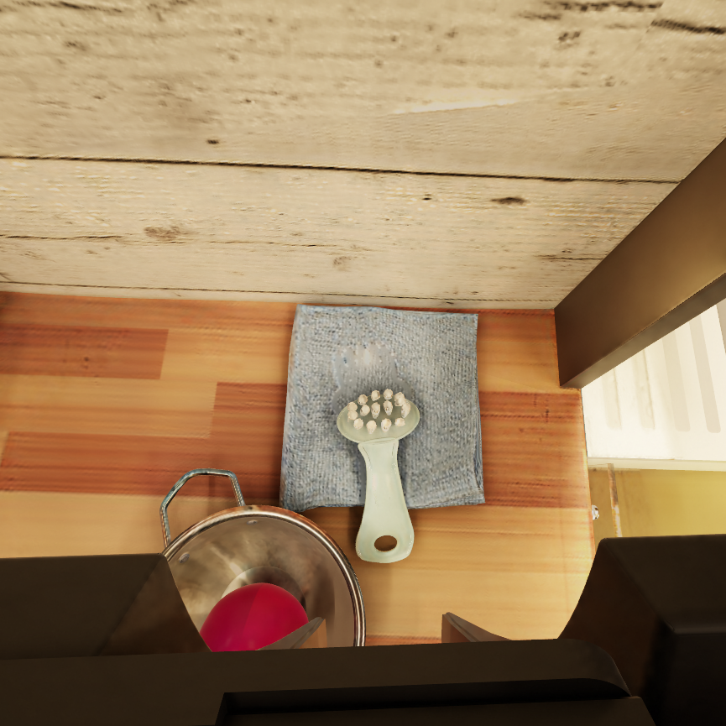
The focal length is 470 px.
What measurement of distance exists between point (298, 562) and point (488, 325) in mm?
158

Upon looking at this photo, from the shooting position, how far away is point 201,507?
0.241 meters

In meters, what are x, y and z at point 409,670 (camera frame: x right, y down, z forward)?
(0.003, 0.022, 0.034)

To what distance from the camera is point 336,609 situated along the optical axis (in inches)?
8.65

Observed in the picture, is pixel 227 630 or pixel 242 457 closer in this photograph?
pixel 227 630

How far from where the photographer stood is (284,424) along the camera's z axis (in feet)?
0.795

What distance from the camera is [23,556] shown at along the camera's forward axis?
238mm

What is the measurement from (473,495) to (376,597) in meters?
0.067

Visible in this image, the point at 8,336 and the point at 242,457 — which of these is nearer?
the point at 242,457

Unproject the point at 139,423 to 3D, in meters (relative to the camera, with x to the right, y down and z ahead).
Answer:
(-0.116, 0.031, 0.253)

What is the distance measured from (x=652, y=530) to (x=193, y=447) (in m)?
0.313

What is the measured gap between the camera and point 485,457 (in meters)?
0.243

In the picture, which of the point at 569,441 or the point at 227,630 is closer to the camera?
the point at 227,630

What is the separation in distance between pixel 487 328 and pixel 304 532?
0.143 m

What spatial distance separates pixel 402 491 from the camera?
8.90 inches

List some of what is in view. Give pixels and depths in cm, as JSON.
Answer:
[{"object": "brush", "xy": [387, 514], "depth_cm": 22.8}]

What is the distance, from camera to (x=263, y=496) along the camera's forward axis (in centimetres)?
24.2

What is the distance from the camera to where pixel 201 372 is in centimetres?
25.9
